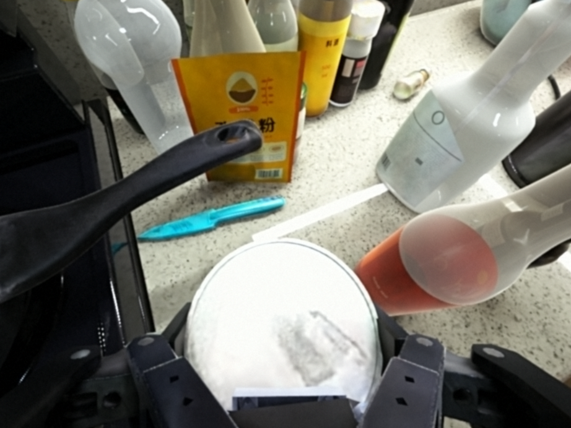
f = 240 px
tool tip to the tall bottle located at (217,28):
0.235 metres
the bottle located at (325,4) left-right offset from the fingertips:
0.053 metres right
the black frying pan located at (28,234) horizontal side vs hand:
left
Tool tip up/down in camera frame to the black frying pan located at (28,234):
up
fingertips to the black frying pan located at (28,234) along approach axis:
0.033 metres
